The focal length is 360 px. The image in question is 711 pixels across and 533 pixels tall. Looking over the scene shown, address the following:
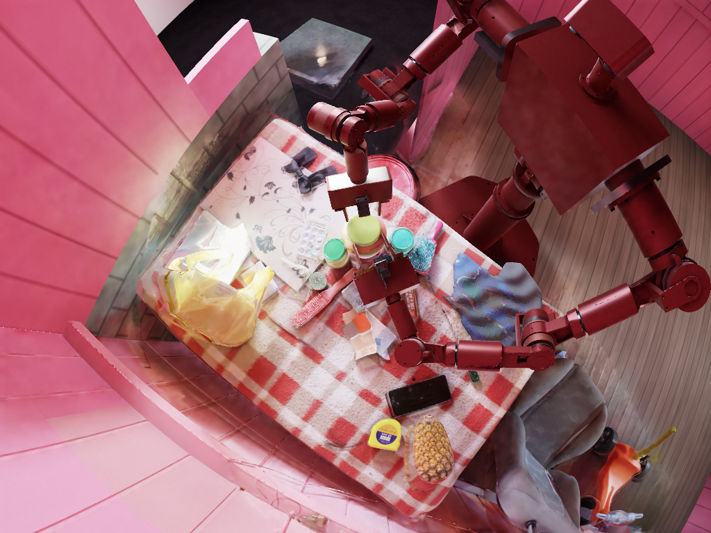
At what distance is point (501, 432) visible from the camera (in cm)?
122.4

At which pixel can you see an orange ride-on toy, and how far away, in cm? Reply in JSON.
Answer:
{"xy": [630, 467], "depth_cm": 131.8}

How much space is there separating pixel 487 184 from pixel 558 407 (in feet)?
3.557

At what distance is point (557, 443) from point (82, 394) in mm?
1801

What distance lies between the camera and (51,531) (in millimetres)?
257

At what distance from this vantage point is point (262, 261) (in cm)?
101.2

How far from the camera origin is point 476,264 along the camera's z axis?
981 mm

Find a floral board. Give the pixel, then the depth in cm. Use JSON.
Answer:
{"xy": [261, 172], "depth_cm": 107.3}

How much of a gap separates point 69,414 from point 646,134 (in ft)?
3.942

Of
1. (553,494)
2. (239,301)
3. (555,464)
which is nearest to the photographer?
(239,301)

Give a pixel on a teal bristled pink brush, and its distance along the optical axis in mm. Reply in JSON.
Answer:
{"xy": [422, 266], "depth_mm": 954}

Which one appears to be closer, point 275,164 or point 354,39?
point 275,164

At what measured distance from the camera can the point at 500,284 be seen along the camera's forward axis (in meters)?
0.953

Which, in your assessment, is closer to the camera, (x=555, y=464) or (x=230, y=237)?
(x=230, y=237)

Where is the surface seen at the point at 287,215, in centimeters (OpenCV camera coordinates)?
(-19.9, -15.0, 103.8)

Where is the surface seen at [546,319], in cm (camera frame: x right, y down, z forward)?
(43.0, 12.0, 73.0)

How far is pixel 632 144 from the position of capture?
45.2 cm

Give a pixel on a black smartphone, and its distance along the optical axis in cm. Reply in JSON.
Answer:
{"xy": [434, 393], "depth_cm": 91.1}

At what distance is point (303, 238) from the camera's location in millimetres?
1019

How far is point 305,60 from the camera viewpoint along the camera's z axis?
2.007m

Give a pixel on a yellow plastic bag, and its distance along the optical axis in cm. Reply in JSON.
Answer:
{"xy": [187, 291], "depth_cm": 90.7}

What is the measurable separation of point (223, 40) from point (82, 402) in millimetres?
1014
